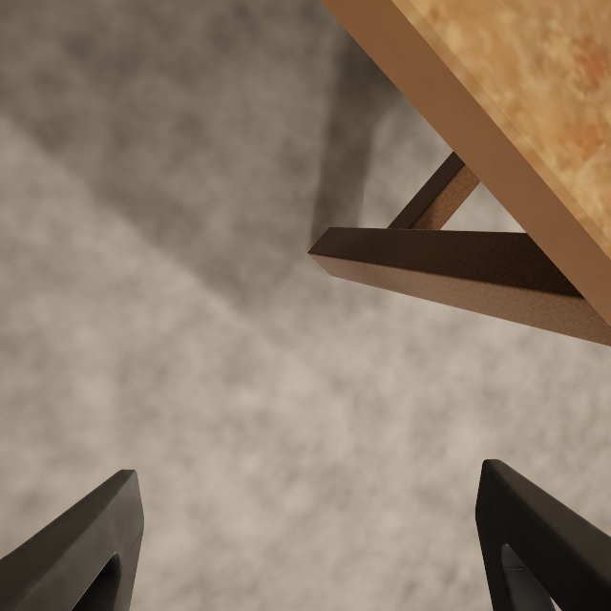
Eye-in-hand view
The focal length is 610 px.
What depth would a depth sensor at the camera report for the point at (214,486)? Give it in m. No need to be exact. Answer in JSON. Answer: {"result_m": 1.02}
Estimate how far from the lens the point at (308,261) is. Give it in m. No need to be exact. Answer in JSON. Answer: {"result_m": 1.02}
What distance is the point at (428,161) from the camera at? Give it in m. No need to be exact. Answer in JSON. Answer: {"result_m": 1.06}
